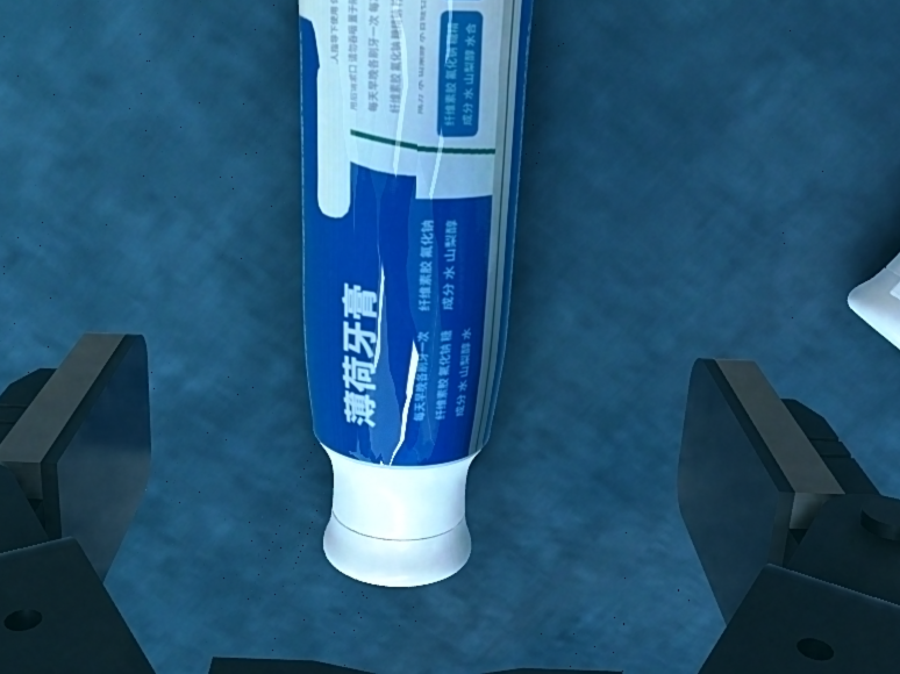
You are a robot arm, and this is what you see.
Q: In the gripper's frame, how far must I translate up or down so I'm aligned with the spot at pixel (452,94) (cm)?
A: up by 2.8 cm
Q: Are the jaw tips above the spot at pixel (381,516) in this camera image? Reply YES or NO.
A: YES
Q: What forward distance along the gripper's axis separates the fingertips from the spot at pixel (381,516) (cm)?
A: 6.8 cm
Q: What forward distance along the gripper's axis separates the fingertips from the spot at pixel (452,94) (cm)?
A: 7.2 cm
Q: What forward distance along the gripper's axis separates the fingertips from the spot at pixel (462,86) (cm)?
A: 7.3 cm
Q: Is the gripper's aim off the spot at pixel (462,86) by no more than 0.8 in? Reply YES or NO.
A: NO
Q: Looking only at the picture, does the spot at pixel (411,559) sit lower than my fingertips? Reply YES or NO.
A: YES
